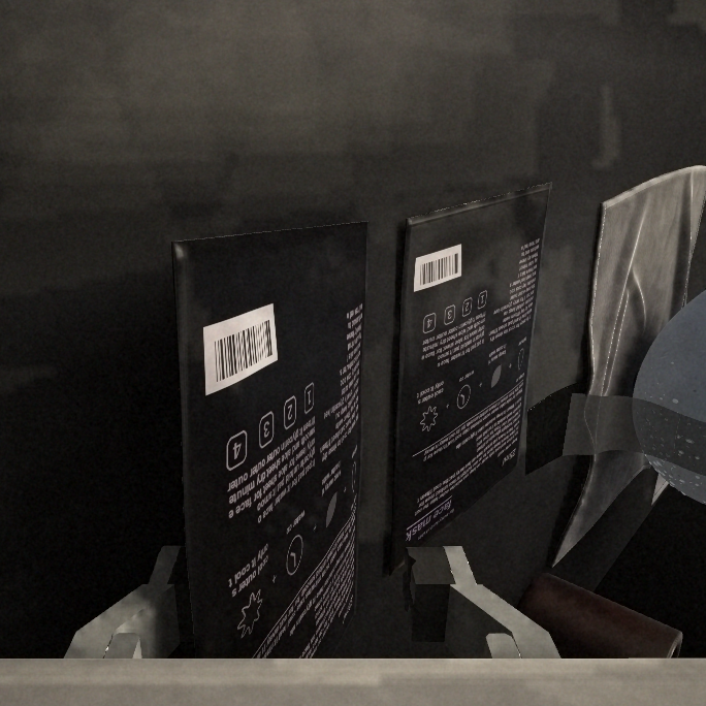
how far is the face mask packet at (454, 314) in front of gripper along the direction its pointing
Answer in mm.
Approx. 144mm.
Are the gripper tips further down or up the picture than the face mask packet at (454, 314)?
Down.
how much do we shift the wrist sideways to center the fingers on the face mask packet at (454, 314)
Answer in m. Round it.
0.07m right.
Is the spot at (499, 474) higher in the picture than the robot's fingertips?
Yes.
